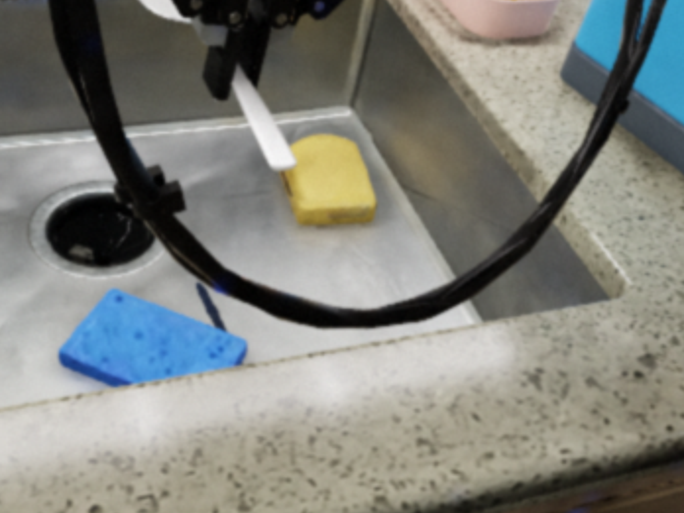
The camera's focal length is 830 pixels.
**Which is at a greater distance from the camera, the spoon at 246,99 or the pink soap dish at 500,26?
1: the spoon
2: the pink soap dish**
2

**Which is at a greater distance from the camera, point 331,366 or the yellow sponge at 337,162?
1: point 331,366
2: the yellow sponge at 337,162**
2

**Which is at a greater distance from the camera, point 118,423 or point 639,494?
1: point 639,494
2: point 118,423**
1

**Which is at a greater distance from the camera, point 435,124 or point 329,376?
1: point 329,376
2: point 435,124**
2

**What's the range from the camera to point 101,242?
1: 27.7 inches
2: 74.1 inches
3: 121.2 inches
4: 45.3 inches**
1

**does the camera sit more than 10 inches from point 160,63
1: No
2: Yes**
2

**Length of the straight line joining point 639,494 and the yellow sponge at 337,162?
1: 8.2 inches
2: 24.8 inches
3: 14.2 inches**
3

